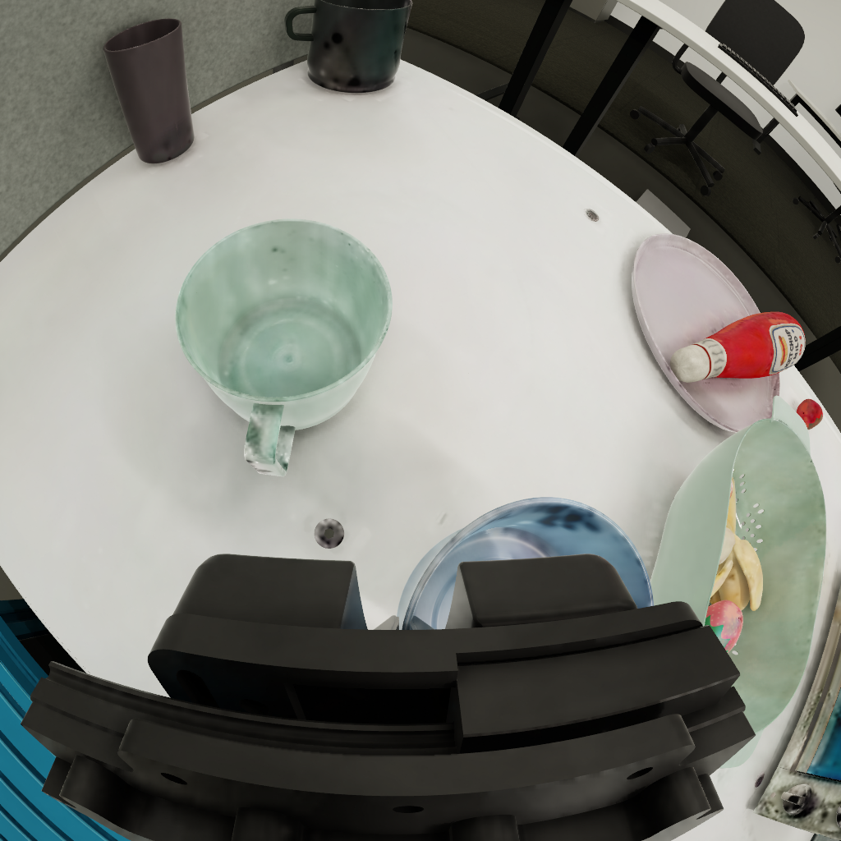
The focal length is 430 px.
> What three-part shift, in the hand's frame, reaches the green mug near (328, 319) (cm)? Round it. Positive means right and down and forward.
(-6, -7, 23)
